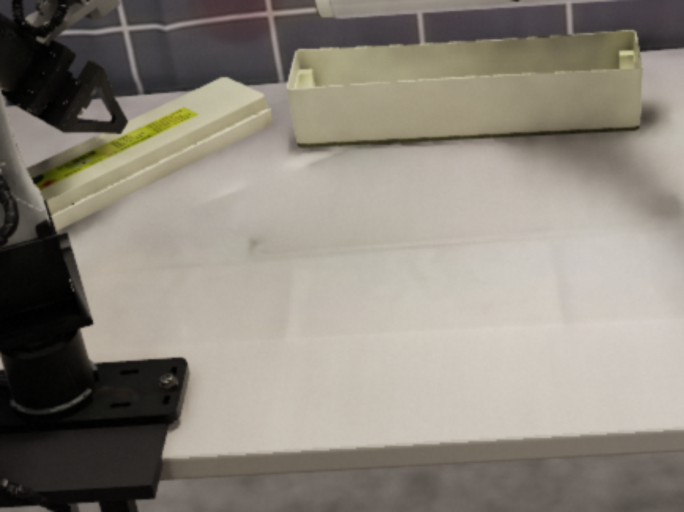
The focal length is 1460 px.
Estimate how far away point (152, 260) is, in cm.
129.7
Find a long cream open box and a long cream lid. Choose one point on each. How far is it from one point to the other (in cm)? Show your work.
Long cream open box: at (410, 87), depth: about 139.3 cm
Long cream lid: at (211, 106), depth: about 146.7 cm
Difference in the image plane: about 19.8 cm
Depth difference = 146.7 - 139.3 = 7.4 cm
Distance = sqrt(difference in the image plane^2 + depth difference^2) = sqrt(19.8^2 + 7.4^2) = 21.1 cm
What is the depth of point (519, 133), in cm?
141.0
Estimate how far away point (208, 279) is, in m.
1.263
